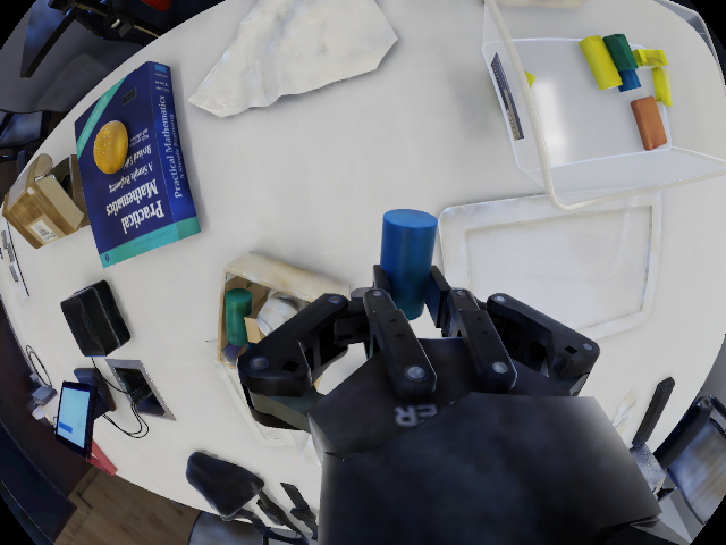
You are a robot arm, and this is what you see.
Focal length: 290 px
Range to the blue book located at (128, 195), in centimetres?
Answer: About 27.9 cm.
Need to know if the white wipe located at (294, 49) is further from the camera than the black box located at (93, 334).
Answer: Nope.
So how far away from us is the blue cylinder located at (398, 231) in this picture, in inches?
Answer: Around 5.7 in.
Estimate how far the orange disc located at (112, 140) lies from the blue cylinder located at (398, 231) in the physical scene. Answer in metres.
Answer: Looks like 0.361 m.
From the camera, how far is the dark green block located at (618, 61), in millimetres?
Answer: 180 mm.
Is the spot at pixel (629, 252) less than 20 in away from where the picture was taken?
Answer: Yep.
